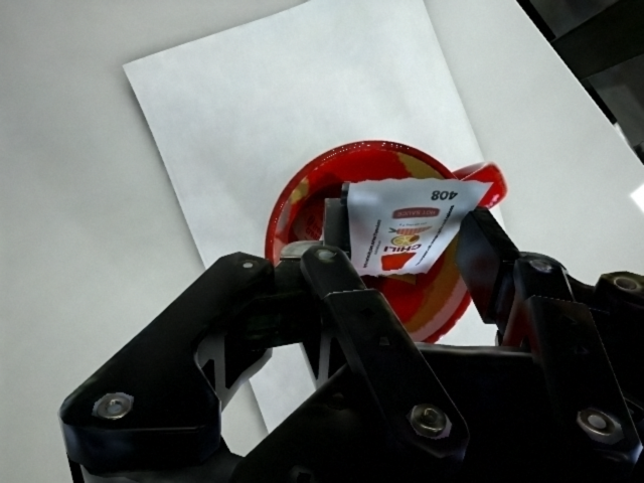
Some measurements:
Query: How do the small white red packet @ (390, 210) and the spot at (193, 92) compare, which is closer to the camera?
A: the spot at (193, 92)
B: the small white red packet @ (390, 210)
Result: B
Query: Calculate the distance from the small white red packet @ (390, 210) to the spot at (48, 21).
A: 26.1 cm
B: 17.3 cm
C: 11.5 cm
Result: A
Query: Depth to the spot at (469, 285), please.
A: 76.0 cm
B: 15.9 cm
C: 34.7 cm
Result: B
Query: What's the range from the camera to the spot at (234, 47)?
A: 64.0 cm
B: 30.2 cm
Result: B
